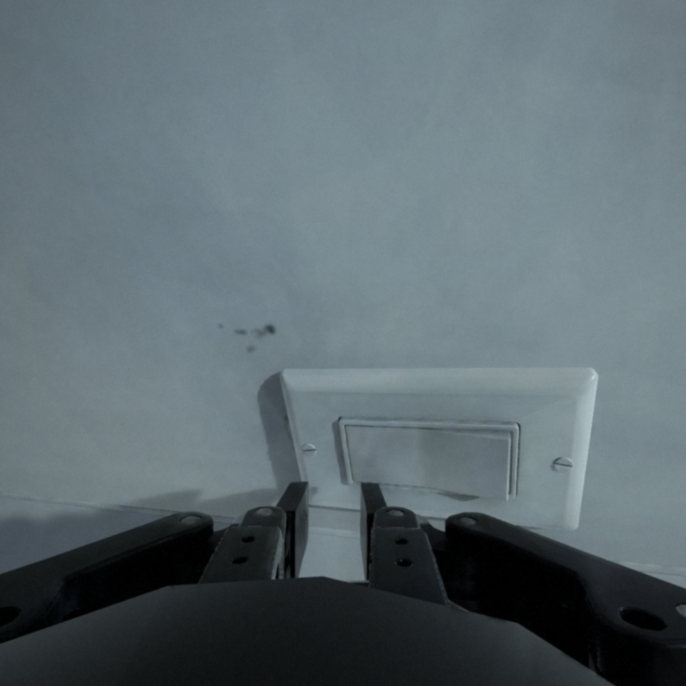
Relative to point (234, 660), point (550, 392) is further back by 113 millimeters.
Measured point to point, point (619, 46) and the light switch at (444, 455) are 129 millimeters apart.
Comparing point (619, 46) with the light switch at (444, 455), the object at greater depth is the light switch at (444, 455).
